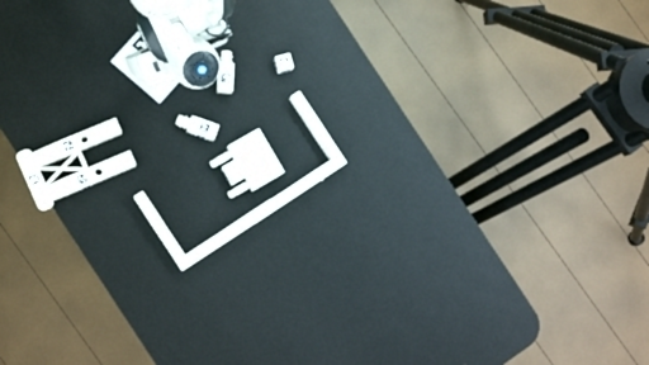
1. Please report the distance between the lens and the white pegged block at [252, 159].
2.41 m
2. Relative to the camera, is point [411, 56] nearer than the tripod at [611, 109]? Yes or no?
no
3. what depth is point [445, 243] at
2.49 m
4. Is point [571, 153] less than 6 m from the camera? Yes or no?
yes
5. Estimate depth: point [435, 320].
2.47 m
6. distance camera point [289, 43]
2.48 m
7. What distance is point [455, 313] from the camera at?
2.47 m
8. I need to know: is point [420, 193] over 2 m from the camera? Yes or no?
yes
